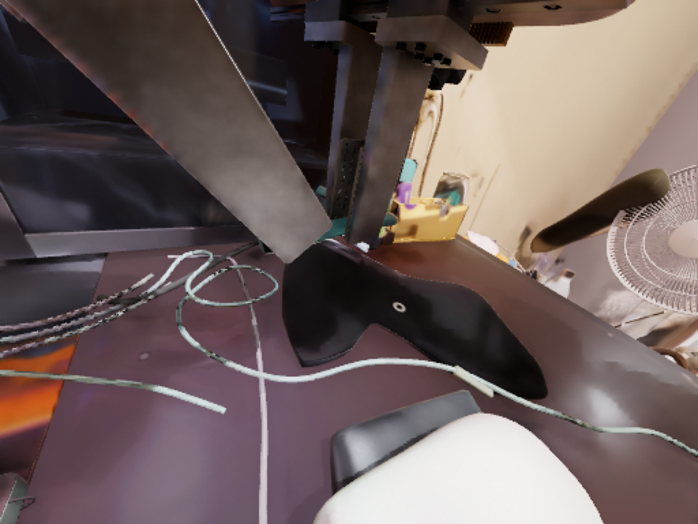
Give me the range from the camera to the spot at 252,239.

The spot at 252,239 has a depth from the camera of 29.8 cm.

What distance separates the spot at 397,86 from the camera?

Relative to the camera, the spot at 397,86 sits at a depth of 9.8 cm.

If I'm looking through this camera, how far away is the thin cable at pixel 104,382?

The thin cable at pixel 104,382 appears at a camera distance of 15.0 cm.

